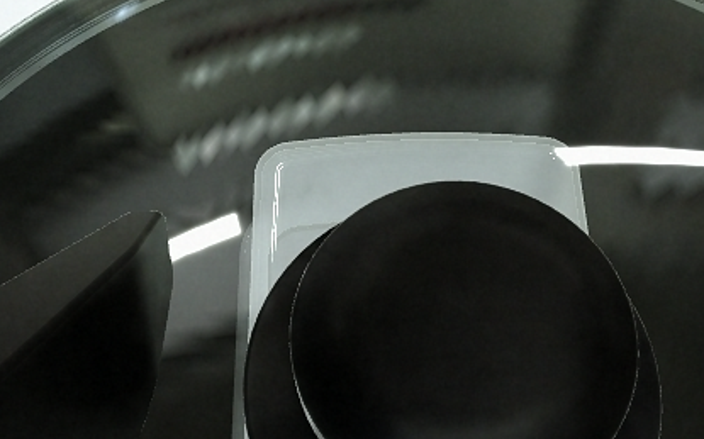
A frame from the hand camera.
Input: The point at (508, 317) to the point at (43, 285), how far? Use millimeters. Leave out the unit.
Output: 53
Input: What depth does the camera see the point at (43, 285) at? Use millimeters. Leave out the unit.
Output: 84
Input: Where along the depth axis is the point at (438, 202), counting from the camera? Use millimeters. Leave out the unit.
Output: 116
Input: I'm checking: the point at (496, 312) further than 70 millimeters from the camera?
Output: yep
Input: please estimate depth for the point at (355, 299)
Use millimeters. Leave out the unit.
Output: 109
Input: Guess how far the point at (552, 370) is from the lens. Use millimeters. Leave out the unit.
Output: 104
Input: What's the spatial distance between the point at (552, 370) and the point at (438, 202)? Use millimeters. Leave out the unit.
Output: 26
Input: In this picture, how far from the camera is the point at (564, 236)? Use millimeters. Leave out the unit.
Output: 114
